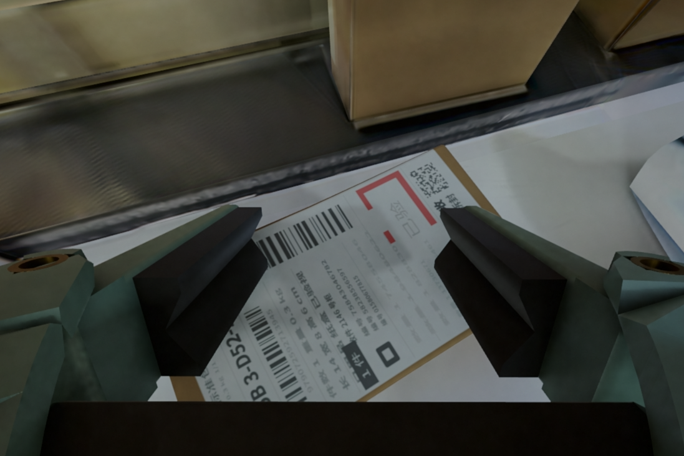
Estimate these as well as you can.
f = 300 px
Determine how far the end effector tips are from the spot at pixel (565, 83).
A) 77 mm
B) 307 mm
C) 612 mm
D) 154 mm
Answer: B)
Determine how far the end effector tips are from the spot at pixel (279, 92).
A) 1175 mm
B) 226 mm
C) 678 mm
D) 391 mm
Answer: B)
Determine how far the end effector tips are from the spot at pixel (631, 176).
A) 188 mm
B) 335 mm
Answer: B)
